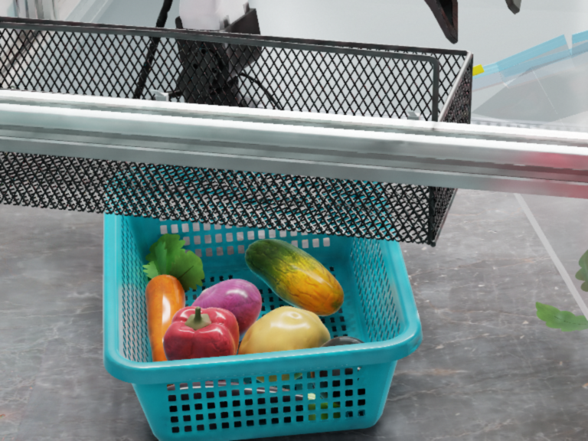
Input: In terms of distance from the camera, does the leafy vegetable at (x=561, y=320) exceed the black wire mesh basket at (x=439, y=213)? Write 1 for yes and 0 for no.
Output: 1
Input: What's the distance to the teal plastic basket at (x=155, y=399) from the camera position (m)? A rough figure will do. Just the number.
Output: 1.5
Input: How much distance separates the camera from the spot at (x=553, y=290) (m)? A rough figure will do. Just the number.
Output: 1.8
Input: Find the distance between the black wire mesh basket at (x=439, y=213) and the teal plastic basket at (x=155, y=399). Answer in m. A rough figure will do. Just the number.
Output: 0.4
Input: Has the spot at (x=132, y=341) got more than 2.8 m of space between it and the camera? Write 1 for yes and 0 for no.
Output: 0
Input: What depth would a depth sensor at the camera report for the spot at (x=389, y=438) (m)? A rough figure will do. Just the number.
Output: 1.6
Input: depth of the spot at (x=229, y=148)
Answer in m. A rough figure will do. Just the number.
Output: 1.2
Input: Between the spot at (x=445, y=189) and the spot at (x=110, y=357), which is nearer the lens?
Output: spot at (x=445, y=189)
